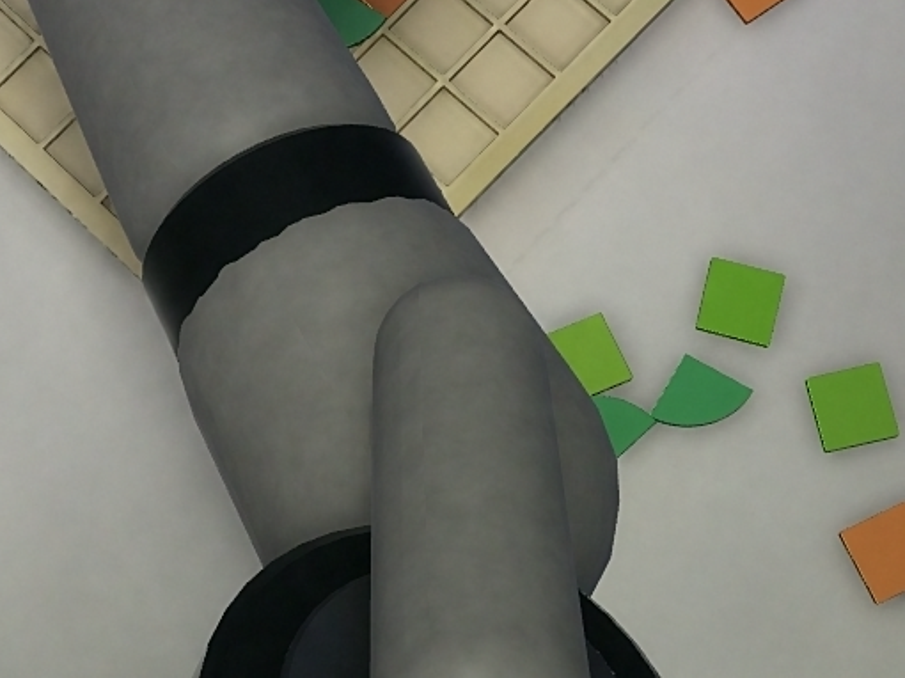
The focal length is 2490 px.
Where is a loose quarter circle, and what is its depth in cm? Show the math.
Location: (707, 387)
Edges: (667, 385), (725, 417)
Span in the image = sqrt((725 - 667)^2 + (417 - 385)^2) = 66 px
Physical span ≈ 2.2 cm
Depth = focal length * physical span / span in the image = 2490 * 2.2 / 66 = 83.0 cm
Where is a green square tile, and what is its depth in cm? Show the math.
Location: (865, 407)
Edges: (843, 369), (860, 445)
Span in the image = sqrt((860 - 843)^2 + (445 - 369)^2) = 78 px
Physical span ≈ 2.6 cm
Depth = focal length * physical span / span in the image = 2490 * 2.6 / 78 = 83.0 cm
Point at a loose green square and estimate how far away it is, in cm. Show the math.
Location: (723, 307)
Edges: (702, 293), (776, 311)
Span in the image = sqrt((776 - 702)^2 + (311 - 293)^2) = 76 px
Physical span ≈ 2.6 cm
Depth = focal length * physical span / span in the image = 2490 * 2.6 / 76 = 85.2 cm
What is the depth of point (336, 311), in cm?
46.8
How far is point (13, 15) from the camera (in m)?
0.91
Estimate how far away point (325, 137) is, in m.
0.49
